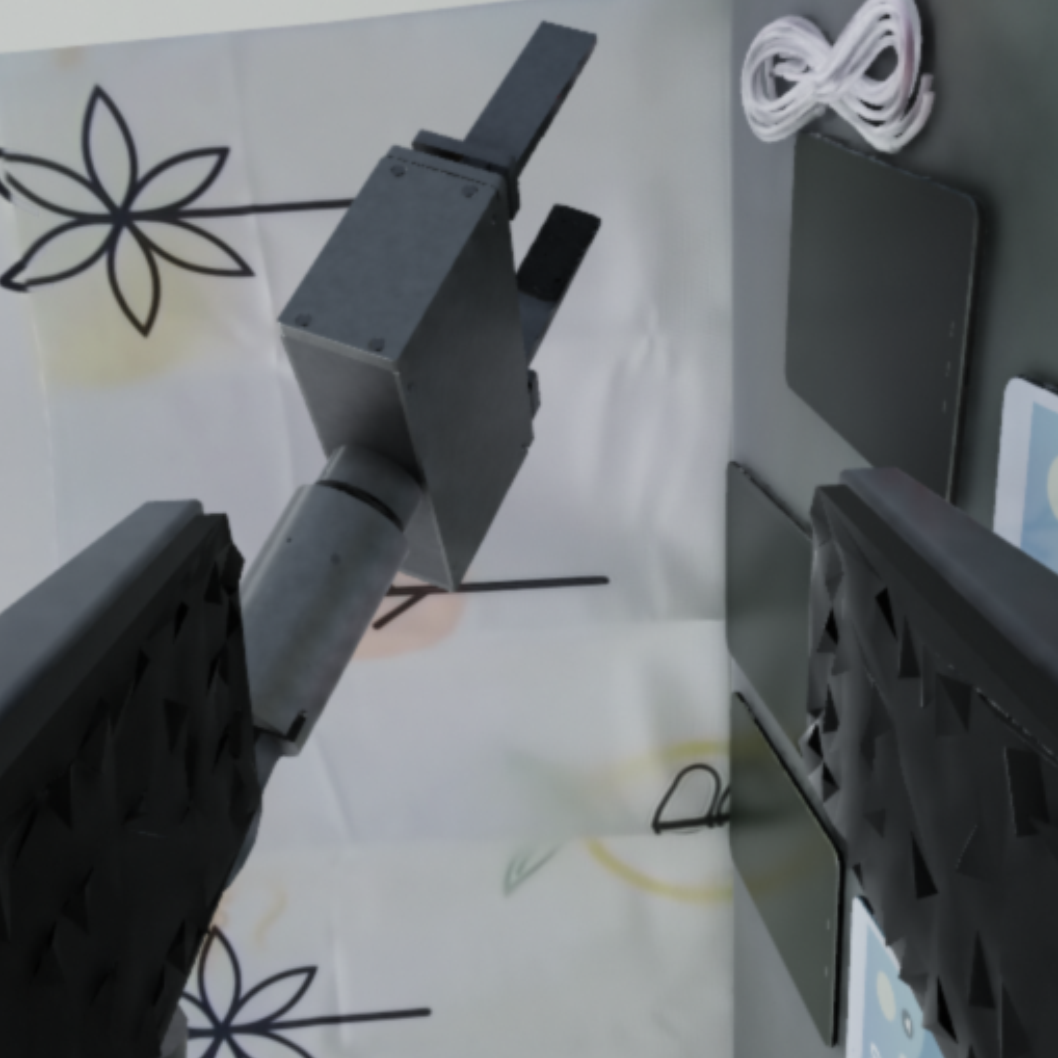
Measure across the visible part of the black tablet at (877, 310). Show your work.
Physical size: about 13.2 cm
Edge pixels: (862, 454), (893, 164)
Apparent size = sqrt((893 - 862)^2 + (454 - 164)^2) = 292 px
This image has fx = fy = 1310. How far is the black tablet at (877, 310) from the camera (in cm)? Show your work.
Depth = focal length * physical size / apparent size = 1310 * 13.2 / 292 = 59.2 cm
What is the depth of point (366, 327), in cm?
41.3
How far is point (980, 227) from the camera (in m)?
0.479
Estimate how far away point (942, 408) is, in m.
0.521
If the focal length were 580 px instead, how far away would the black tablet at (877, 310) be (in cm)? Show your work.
Depth = focal length * physical size / apparent size = 580 * 13.2 / 292 = 26.2 cm
